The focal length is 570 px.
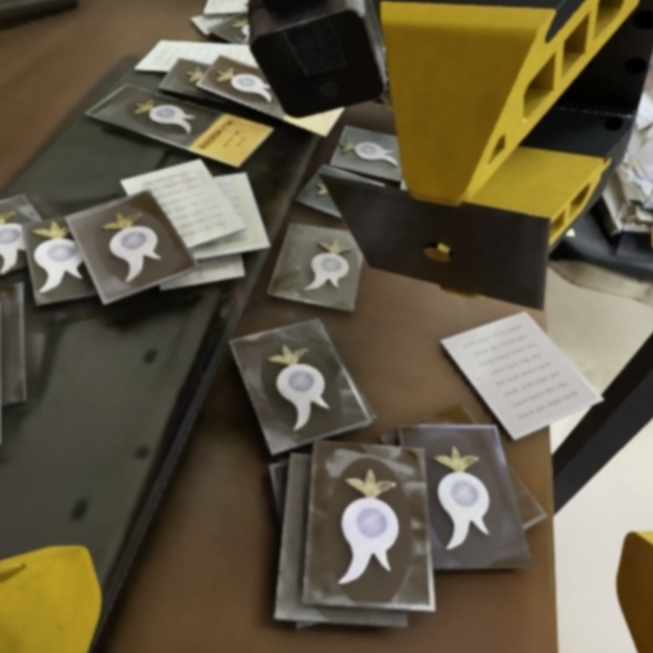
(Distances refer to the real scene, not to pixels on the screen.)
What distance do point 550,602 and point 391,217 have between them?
0.146m

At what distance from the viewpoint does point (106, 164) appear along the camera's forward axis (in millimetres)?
302

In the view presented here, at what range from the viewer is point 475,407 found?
244 mm

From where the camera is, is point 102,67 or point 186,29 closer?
point 102,67

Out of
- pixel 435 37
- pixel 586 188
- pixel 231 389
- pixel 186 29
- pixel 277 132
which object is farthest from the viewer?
pixel 186 29

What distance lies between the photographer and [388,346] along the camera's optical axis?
0.861 ft

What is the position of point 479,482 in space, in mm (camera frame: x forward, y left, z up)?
(210, -58, -59)

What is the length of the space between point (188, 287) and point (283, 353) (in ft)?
0.173

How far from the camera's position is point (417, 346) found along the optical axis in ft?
0.866

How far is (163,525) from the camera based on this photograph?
0.654 feet

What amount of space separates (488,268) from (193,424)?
134 millimetres

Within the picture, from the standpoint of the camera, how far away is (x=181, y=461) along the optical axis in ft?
0.708

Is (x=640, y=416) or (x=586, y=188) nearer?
(x=586, y=188)

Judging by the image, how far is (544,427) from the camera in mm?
240

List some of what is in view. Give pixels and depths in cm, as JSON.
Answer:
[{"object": "small square packet", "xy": [118, 263], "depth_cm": 23.7}, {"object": "small clear packet", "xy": [281, 381], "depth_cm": 22.7}]

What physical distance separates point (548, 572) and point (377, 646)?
6.8 centimetres

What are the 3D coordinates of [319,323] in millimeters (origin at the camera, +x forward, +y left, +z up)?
(252, 3, 1)

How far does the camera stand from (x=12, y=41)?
0.416 metres
